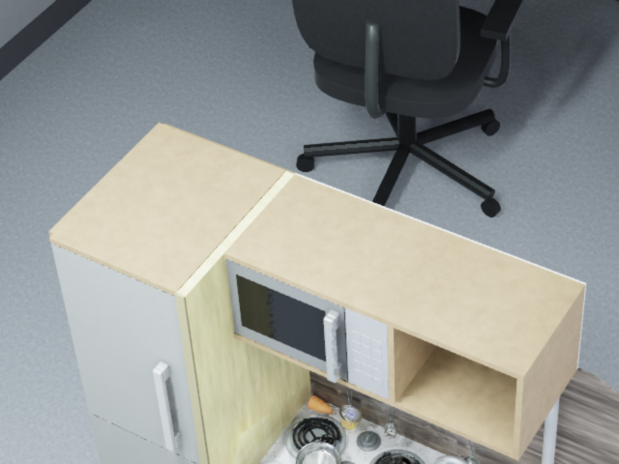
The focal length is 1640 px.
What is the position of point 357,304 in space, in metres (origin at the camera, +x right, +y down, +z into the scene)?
(0.086, 0.129, 2.947)

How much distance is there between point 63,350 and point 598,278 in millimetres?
1509

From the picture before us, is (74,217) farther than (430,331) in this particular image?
Yes

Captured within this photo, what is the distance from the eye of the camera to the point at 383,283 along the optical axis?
9.776 feet

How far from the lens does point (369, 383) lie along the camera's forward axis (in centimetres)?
306.8

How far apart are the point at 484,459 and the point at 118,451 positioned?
0.778 m

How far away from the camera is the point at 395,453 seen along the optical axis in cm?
351.8

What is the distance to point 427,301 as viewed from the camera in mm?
2944

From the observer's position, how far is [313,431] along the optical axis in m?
3.588

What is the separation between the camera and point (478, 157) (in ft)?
16.460

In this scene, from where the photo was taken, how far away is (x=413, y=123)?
4.826 metres

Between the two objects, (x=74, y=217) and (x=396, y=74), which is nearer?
(x=74, y=217)

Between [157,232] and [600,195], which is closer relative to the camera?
[157,232]

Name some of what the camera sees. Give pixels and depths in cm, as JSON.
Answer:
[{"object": "freezer door", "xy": [141, 364], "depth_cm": 322.2}, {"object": "microwave door", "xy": [277, 318], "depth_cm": 309.7}]

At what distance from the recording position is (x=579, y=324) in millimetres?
3016

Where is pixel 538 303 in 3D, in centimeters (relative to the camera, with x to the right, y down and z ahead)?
(40.8, 12.7, 292.7)

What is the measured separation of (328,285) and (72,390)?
1.625 metres

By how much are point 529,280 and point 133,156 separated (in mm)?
839
